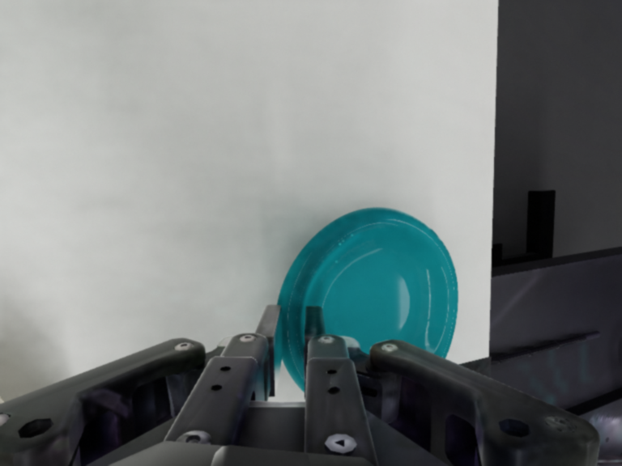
1. Work out how far point (615, 344) is from the camera's viewpoint. Round it.
42 centimetres
2. Between point (33, 76) and point (615, 344), how far is it? Round it.
51 centimetres
3. So how far away from us is point (466, 300) in this picture? Round it.
27 centimetres
4. What depth does the camera see point (538, 14) at? Round it.
131 centimetres
5. What is the depth value of point (33, 76)? Round it.
16 centimetres
6. Less than 11 centimetres between the lens and point (388, 110)? Yes or no?
no
